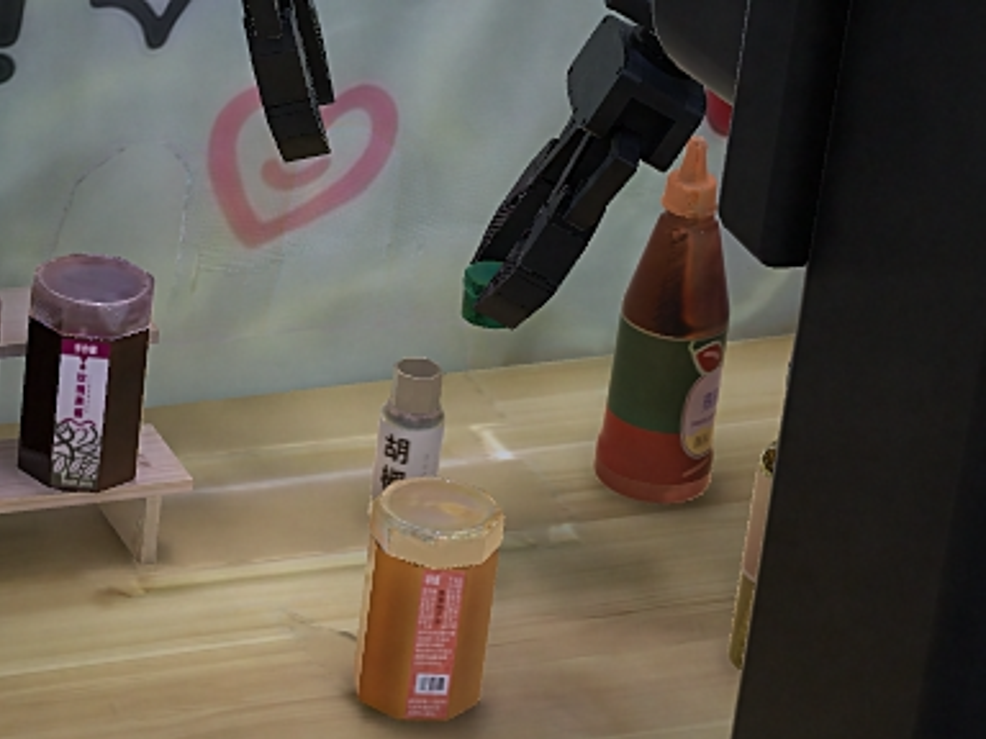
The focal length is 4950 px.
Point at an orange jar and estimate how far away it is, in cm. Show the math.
Location: (419, 663)
Edges: (359, 623), (487, 639)
Span in pixels = √((487 − 359)² + (639 − 623)²) = 129 px
True span ≈ 6.9 cm
Depth = focal length × true span / span in pixels = 4950 × 6.9 / 129 = 264.8 cm
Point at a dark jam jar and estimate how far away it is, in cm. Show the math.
Location: (65, 399)
Edges: (23, 401), (143, 411)
Span in pixels = √((143 − 23)² + (411 − 401)²) = 120 px
True span ≈ 6.6 cm
Depth = focal length × true span / span in pixels = 4950 × 6.6 / 120 = 272.2 cm
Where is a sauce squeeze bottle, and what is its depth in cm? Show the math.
Location: (650, 422)
Edges: (648, 502), (682, 215)
Span in pixels = √((682 − 648)² + (502 − 215)²) = 289 px
True span ≈ 17.4 cm
Depth = focal length × true span / span in pixels = 4950 × 17.4 / 289 = 298.0 cm
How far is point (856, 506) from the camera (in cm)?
225.9
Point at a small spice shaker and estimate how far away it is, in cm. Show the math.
Location: (419, 440)
Edges: (377, 432), (443, 440)
Span in pixels = √((443 − 377)² + (440 − 432)²) = 66 px
True span ≈ 3.8 cm
Depth = focal length × true span / span in pixels = 4950 × 3.8 / 66 = 285.0 cm
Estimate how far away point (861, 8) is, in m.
2.205
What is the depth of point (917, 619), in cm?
221.7
